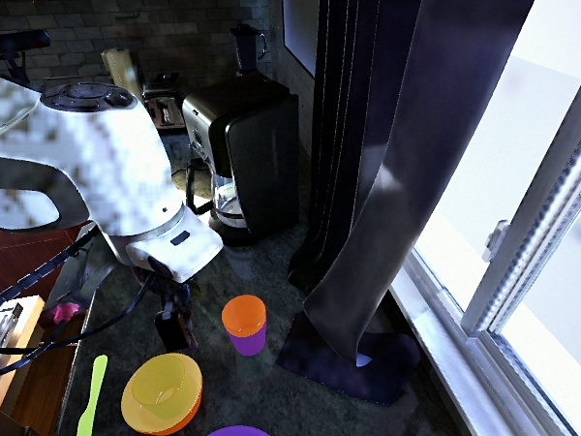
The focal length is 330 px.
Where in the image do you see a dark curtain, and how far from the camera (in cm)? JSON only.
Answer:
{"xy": [378, 189], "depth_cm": 42.0}

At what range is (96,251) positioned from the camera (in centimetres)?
38.7

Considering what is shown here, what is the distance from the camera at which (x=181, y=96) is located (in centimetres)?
130.4

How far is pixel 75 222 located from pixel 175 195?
0.309 feet

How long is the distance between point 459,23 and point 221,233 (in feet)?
2.350

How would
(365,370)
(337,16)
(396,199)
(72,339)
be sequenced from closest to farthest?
1. (72,339)
2. (396,199)
3. (337,16)
4. (365,370)

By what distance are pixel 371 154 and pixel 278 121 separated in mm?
322

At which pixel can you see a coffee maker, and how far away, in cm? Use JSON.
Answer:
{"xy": [260, 109], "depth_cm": 67.8}

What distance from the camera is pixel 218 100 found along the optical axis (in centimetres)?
70.1

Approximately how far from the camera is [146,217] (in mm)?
340

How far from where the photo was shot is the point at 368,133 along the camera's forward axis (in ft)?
1.387

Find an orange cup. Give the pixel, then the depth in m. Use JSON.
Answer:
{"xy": [250, 309], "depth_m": 0.638}

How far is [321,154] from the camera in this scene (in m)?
0.740

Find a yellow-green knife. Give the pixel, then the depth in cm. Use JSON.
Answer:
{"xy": [102, 362], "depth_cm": 63.5}

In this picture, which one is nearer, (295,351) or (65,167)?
(65,167)

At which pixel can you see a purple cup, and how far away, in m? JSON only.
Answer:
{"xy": [255, 344], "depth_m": 0.602}

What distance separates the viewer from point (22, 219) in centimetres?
30.9

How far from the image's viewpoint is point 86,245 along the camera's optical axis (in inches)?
15.89

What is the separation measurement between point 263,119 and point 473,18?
47.5 centimetres

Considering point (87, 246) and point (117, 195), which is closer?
point (117, 195)

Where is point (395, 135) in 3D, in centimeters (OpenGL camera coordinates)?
(11.9, 9.4, -36.4)

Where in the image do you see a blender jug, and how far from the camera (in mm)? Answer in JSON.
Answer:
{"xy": [242, 54], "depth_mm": 1488}

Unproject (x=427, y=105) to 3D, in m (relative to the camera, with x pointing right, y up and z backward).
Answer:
(0.135, 0.111, -0.316)
